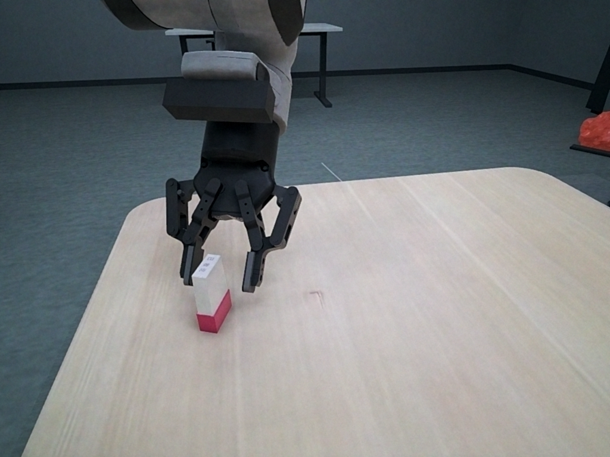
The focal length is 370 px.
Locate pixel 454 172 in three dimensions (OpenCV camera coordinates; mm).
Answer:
(266, -99, 652)

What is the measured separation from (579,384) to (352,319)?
0.189 metres

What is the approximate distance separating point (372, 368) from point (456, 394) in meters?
0.067

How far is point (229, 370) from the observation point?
0.311m

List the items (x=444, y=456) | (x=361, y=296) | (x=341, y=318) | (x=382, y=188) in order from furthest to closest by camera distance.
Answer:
(x=382, y=188)
(x=361, y=296)
(x=341, y=318)
(x=444, y=456)

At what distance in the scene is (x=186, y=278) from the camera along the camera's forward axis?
34.7 cm

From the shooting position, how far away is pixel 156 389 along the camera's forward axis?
0.971 ft

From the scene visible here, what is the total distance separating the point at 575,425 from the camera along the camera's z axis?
0.269 m

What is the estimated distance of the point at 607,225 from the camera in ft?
1.644

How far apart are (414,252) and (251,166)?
228 mm

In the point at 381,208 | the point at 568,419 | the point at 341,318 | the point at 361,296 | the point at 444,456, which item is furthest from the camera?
the point at 381,208

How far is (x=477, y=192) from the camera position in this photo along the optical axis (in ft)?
1.925

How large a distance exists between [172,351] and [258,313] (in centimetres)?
8.5

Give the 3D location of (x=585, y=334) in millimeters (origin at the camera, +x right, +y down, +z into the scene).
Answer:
(260, 98, 341)

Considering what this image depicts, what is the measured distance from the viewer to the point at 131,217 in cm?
52.8

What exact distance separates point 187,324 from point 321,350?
13.2cm

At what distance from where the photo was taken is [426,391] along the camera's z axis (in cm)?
29.2

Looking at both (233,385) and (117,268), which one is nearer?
(233,385)

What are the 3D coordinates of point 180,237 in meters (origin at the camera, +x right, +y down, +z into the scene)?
(-0.122, 0.009, 0.360)

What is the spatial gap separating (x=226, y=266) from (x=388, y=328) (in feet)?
0.644

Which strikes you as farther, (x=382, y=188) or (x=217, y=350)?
(x=382, y=188)

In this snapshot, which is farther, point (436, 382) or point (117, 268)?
point (117, 268)

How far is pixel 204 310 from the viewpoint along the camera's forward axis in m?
0.333
